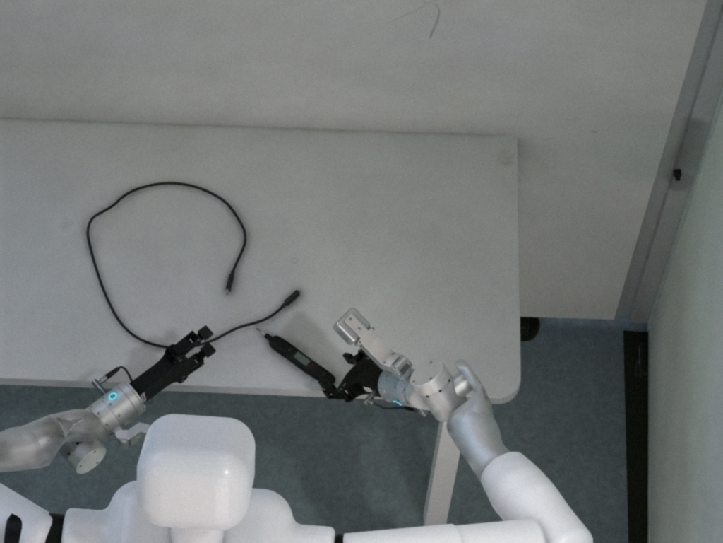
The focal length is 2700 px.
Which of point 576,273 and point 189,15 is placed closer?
point 189,15

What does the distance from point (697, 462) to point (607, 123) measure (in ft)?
1.93

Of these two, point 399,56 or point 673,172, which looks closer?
point 399,56

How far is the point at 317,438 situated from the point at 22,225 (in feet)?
2.96

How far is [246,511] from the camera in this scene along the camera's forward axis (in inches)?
141.74

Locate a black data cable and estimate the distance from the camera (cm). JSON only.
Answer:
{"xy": [229, 285], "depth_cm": 441.9}

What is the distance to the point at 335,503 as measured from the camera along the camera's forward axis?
506.4 cm

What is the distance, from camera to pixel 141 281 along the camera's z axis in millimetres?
4430

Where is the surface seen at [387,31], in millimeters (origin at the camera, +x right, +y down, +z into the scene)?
(42, -382, 4299)

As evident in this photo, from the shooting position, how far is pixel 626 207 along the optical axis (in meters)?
4.81

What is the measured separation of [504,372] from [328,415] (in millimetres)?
824

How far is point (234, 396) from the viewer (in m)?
5.16

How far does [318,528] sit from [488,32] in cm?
93.8

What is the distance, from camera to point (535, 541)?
12.573ft

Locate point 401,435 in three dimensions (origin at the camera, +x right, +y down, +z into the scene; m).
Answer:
(0.076, 0.311, 5.134)

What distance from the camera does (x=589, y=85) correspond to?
174.71 inches

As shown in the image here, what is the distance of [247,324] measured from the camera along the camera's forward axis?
172.18 inches

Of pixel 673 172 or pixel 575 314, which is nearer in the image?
pixel 673 172
